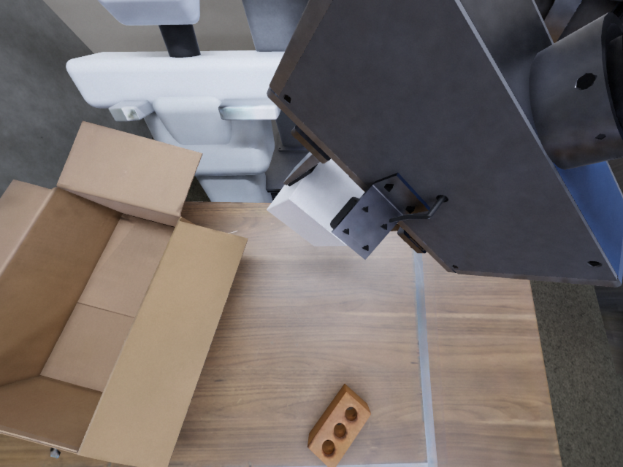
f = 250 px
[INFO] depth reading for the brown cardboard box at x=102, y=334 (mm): 469
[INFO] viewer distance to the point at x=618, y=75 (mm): 59
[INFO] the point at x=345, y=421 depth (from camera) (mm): 382
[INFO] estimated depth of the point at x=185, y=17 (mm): 502
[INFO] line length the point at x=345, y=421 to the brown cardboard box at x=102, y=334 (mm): 449
